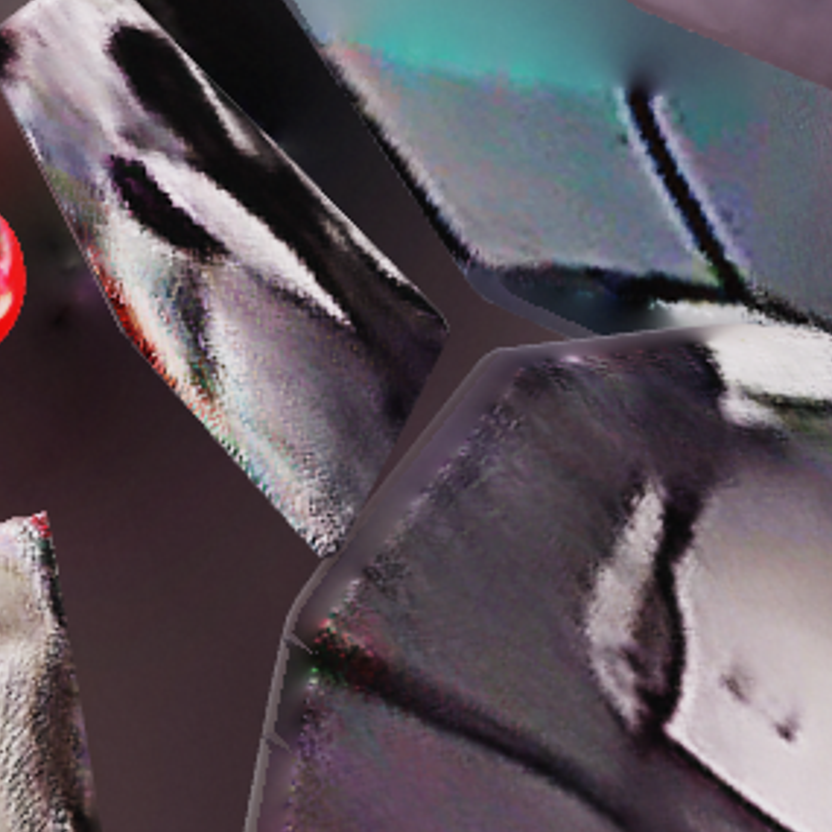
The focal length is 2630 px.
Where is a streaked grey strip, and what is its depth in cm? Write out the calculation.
Position in the image: (153, 185)
Edges: (119, 329), (300, 171)
Apparent size = √((300 − 119)² + (329 − 171)²) = 240 px
Actual size ≈ 6.2 cm
Depth = focal length × actual size / apparent size = 2630 × 6.2 / 240 = 67.9 cm
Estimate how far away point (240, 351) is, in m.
0.636
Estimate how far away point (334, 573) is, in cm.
60.4
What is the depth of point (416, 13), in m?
0.661
